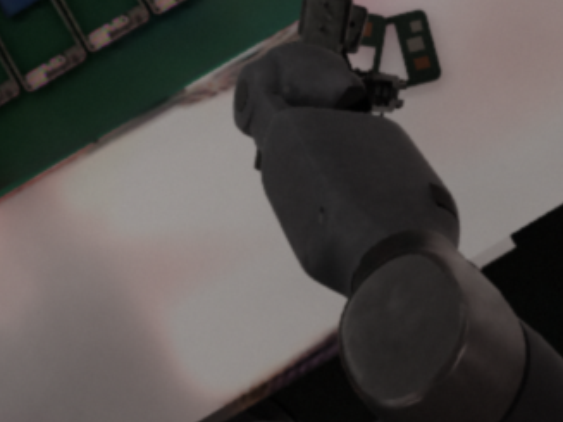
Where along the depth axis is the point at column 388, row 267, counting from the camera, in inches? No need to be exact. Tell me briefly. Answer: Maybe 27 inches.
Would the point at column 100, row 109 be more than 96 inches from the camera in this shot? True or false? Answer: False
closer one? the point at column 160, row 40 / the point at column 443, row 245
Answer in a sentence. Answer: It looks like the point at column 443, row 245 is nearer.
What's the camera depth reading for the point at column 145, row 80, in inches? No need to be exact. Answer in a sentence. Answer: It's 52 inches away.
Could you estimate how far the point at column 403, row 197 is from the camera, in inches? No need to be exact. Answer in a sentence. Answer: I'd estimate 31 inches.
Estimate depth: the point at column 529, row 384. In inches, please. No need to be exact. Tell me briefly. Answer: Approximately 26 inches.
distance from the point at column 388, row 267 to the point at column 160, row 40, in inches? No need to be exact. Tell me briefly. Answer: Just about 27 inches.
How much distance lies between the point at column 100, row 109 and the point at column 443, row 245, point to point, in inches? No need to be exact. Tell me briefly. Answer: Just about 26 inches.
